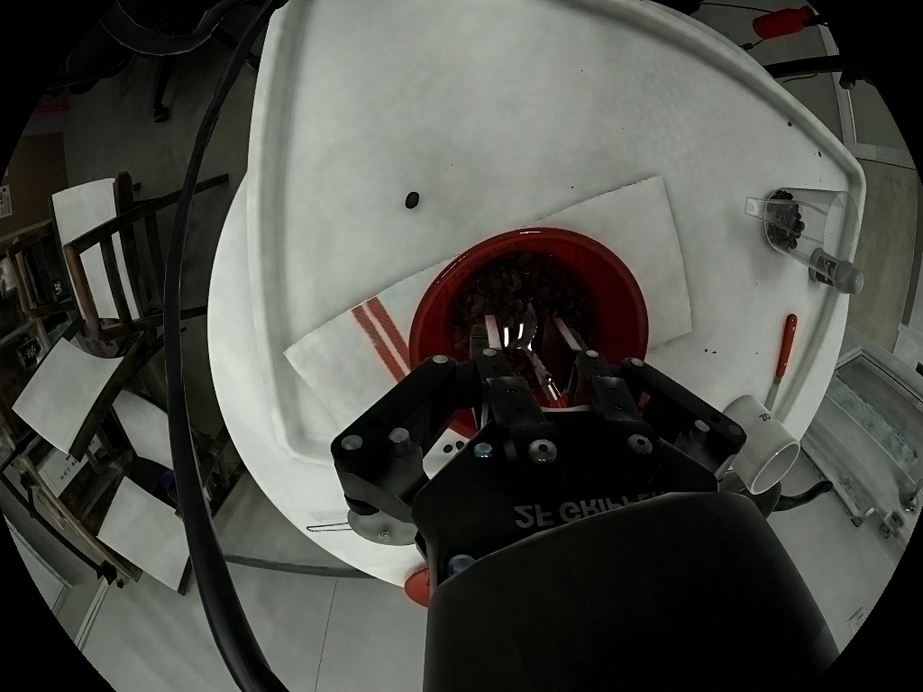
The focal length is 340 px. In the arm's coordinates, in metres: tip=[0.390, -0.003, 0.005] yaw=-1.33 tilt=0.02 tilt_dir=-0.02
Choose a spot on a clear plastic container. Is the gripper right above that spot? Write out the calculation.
Clear plastic container: pixel (803, 234)
Spot straight below the gripper: (505, 298)
Offset right in the image ~ 0.226 m
Offset up in the image ~ 0.086 m
Image right, in the arm's axes = (cos(yaw), sin(yaw)) = (cos(-1.33), sin(-1.33)) = (0.238, -0.971)
Image up, in the arm's axes = (-sin(yaw), cos(yaw)) = (0.971, 0.238)
Move = offset right * image right + offset up * image up = 0.226 * (0.238, -0.971) + 0.086 * (0.971, 0.238) = (0.137, -0.199) m
Goal = tip + move = (0.390, -0.003) + (0.137, -0.199) = (0.527, -0.202) m
Distance to move = sqrt(0.137**2 + (-0.199)**2) = 0.242 m
Lined up (within 0.02 m)? 0.242 >= 0.02, so no
